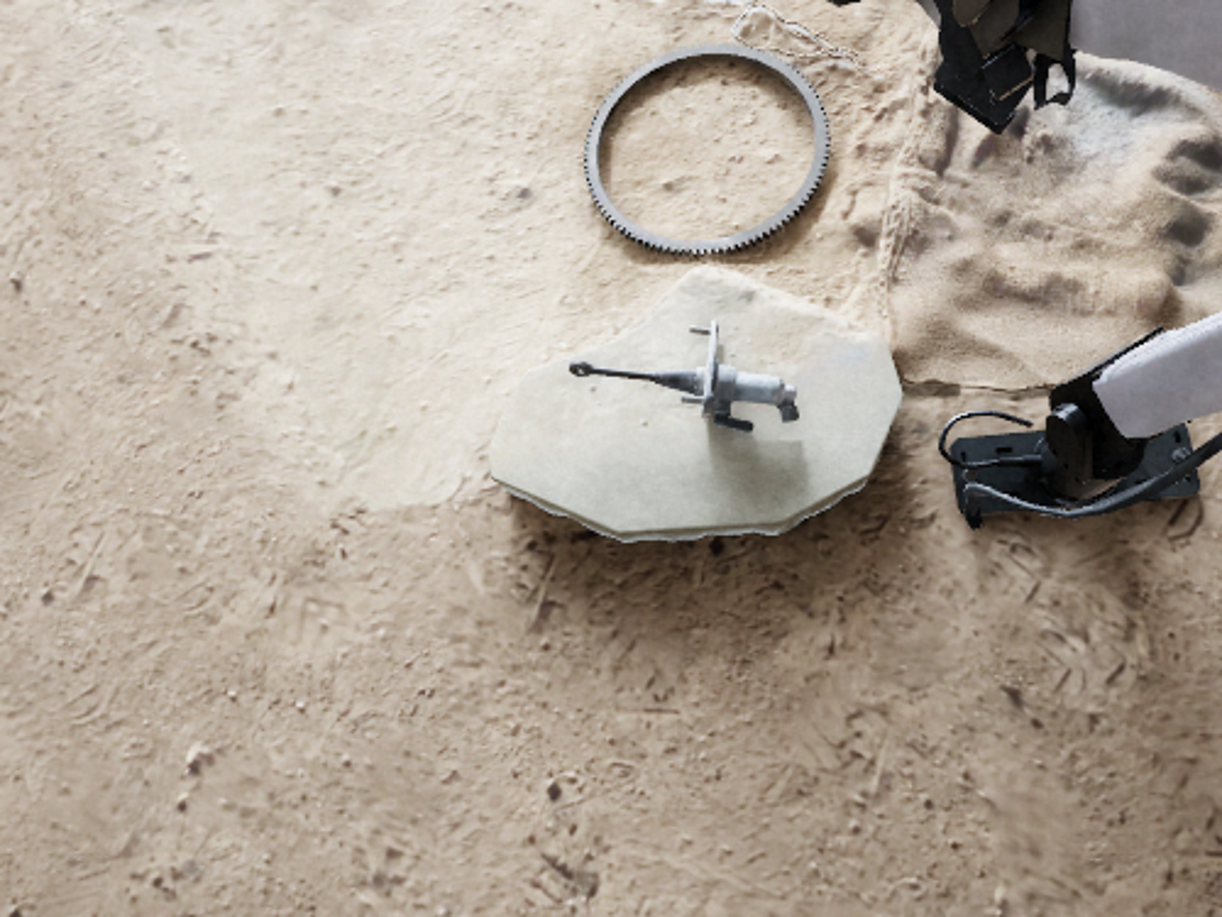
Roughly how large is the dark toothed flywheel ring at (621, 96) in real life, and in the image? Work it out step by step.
True size: about 24.8 cm
Opposite edges: (584, 149), (828, 149)
Size in pixels = 828 - 584 = 244 px
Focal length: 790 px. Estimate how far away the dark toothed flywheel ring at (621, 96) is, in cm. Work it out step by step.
Distance = focal length * true size / size in pixels = 790 * 24.8 / 244 = 80.3 cm
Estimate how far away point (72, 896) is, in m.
0.695
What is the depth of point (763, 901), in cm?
64.3
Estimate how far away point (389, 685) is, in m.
0.709
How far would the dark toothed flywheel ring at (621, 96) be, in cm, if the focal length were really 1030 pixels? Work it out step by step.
Distance = focal length * true size / size in pixels = 1030 * 24.8 / 244 = 104.7 cm
